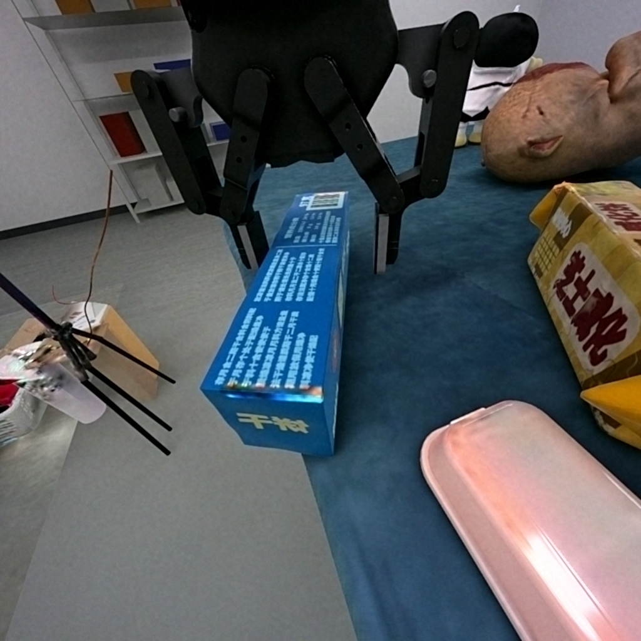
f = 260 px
Depth comparison of the blue biscuit box located at (301, 292) and the brown plush toy located at (566, 100): the farther is the brown plush toy.
The estimated distance from the blue biscuit box located at (301, 292) to the brown plush toy located at (566, 100) is 14 inches.
Relative to the surface at (410, 250), the surface at (48, 419) is further back by 31 inches.
